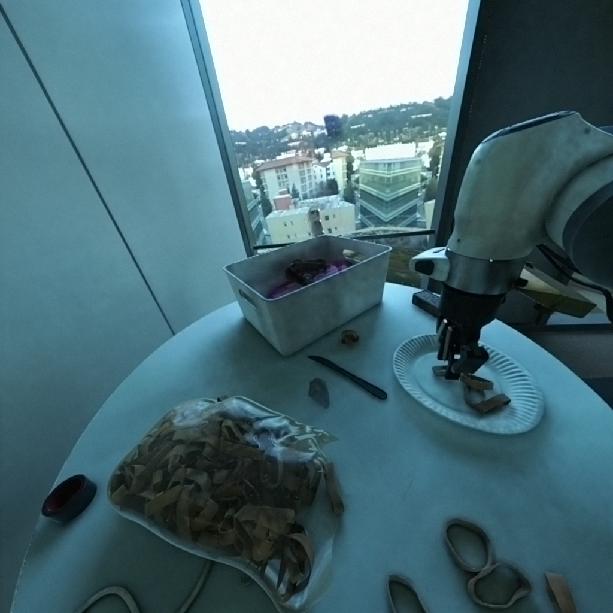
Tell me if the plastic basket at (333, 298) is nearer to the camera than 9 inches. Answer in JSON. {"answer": false}
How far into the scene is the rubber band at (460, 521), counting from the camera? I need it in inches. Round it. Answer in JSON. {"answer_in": 10}
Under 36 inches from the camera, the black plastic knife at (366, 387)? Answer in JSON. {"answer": true}
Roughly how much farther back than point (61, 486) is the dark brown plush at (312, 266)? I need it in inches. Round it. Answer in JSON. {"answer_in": 12}
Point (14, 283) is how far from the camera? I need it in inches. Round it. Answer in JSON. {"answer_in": 20}
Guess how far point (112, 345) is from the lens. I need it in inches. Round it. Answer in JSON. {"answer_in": 29}
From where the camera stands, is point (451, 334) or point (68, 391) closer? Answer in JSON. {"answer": "point (451, 334)"}
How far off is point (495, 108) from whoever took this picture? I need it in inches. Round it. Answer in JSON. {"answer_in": 52}
